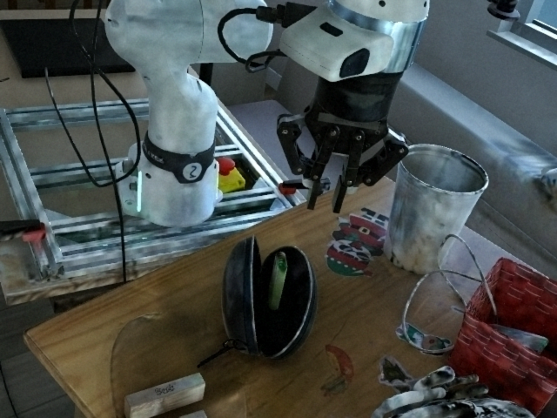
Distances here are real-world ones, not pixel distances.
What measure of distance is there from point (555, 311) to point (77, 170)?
87.6 cm

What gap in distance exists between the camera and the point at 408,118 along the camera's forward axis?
2000 mm

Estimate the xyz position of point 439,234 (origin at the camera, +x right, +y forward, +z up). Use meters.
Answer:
(0.201, 0.823, -0.032)

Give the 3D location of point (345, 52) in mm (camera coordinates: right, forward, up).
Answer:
(54, 531, 126)

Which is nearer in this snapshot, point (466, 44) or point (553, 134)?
point (553, 134)

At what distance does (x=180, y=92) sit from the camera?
100.1 centimetres

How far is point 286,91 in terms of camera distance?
2474mm

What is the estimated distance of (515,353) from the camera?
2.199 ft

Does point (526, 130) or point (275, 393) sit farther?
point (526, 130)

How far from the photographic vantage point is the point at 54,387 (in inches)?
67.96

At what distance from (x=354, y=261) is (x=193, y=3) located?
0.437m

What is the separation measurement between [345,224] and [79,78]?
970 millimetres

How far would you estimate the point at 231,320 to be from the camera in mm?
682

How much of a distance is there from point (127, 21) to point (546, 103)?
5.685ft

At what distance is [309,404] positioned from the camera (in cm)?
66.5

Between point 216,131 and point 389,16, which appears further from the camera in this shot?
point 216,131

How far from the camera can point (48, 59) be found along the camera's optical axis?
64.15 inches
